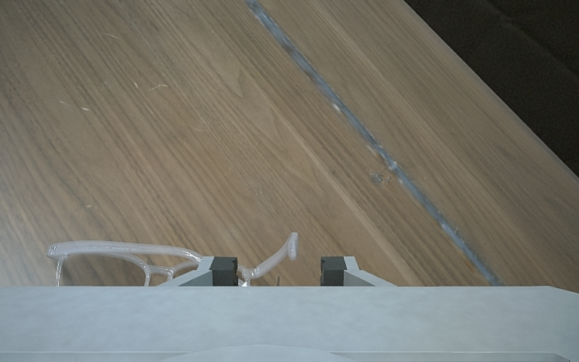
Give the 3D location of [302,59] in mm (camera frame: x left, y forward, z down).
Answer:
(-15, 519, -140)

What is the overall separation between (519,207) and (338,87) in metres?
0.25

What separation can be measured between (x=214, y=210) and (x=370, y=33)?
36.4 centimetres

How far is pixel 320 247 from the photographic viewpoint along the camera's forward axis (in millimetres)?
387

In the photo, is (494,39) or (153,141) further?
(494,39)

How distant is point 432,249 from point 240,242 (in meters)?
0.19

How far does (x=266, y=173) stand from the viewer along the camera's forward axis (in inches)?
16.16

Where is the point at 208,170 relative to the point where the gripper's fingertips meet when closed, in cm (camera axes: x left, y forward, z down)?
(6.6, 19.0, -4.9)

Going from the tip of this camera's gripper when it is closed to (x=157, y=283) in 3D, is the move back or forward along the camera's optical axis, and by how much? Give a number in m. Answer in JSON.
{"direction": "forward", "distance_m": 0.121}

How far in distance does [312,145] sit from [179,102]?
136 mm

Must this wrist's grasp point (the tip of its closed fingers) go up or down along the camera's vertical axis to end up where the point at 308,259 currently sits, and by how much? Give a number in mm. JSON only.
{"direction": "down", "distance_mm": 26}

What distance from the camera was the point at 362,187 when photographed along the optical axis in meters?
0.44

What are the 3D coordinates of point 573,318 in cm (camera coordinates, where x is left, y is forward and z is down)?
(-7.9, 12.5, 3.8)

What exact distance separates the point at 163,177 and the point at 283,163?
113 mm

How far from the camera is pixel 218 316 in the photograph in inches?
5.00

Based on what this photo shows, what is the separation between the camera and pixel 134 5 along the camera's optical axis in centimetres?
46.9

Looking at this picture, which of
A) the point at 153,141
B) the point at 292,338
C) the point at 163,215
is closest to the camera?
the point at 292,338

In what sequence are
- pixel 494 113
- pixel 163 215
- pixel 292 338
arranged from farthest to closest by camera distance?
pixel 494 113 > pixel 163 215 > pixel 292 338

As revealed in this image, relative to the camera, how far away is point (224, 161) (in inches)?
15.79

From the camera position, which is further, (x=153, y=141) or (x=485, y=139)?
(x=485, y=139)

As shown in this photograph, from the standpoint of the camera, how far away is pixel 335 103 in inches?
19.61

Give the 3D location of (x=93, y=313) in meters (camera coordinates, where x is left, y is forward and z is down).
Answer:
(0.056, 0.129, 0.038)

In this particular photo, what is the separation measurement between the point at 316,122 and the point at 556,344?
14.69 inches

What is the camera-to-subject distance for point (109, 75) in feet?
1.34

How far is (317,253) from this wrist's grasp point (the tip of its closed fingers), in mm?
187

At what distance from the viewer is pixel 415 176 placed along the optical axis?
1.574 feet

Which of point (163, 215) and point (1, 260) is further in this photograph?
point (163, 215)
